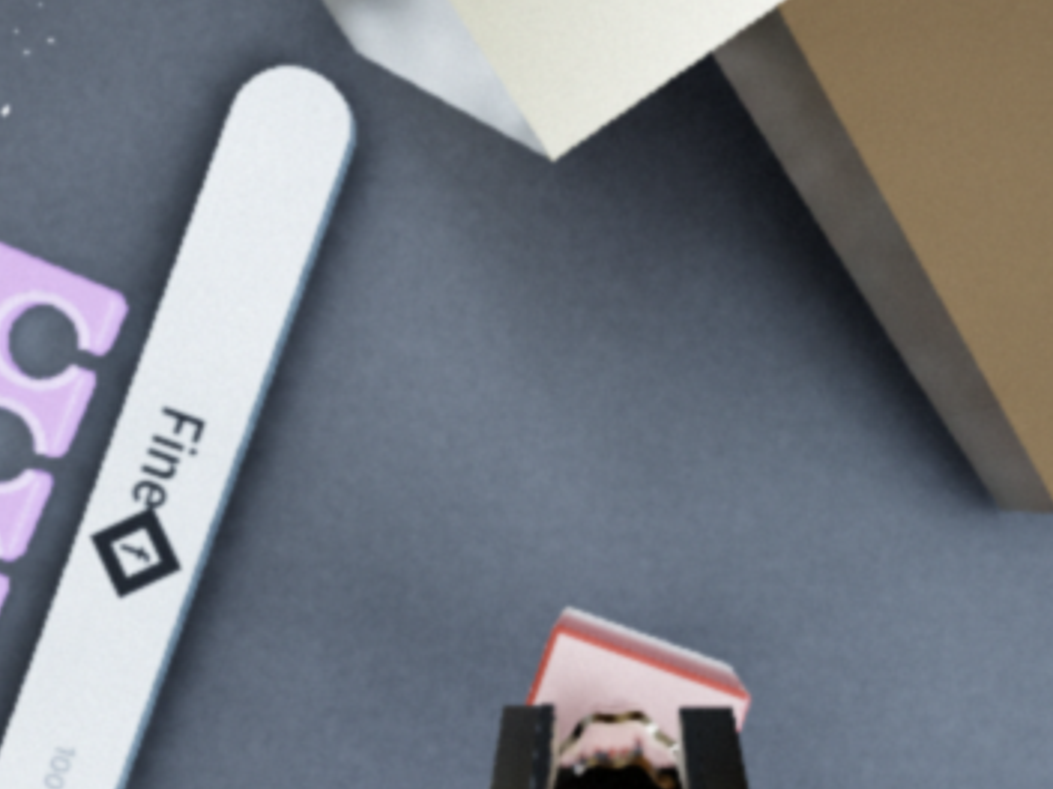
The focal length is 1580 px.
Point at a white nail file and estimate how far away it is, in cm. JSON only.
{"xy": [204, 369], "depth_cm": 29.3}
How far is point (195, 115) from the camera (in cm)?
30.1
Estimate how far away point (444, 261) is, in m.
0.301
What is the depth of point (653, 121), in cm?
30.0
